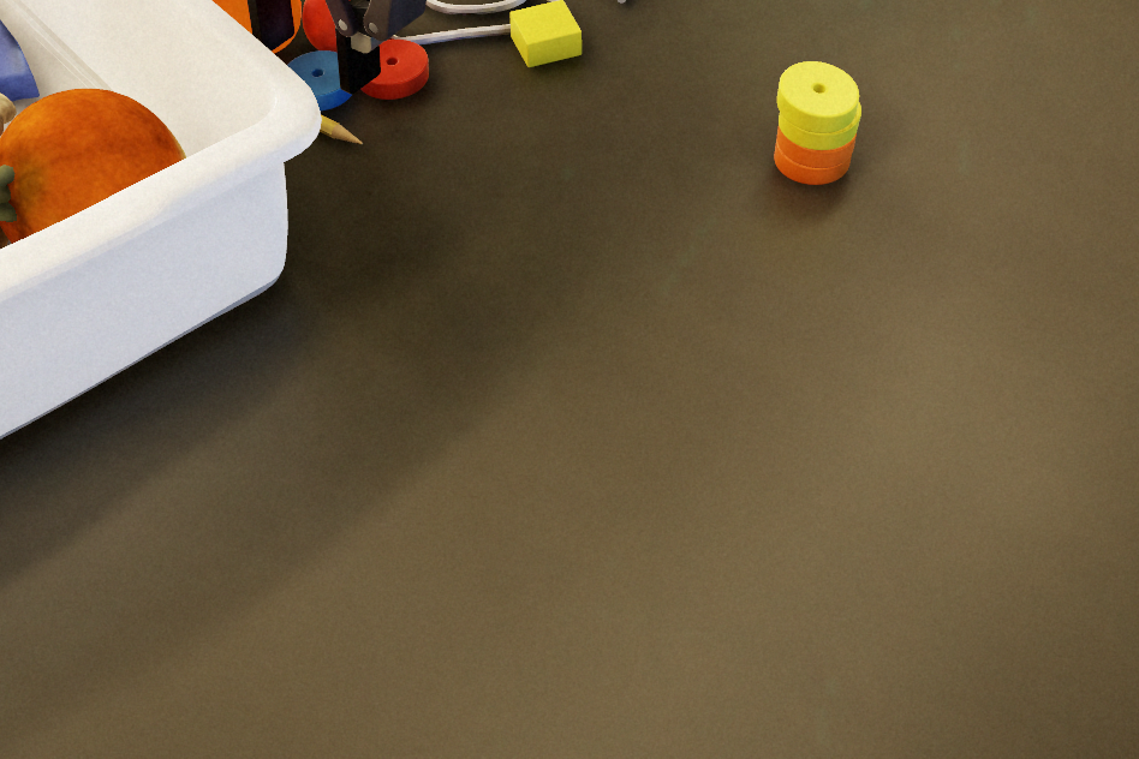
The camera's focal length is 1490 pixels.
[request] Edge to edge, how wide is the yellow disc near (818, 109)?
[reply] About 0.034 m.
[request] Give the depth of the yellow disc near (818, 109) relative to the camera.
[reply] About 0.640 m.
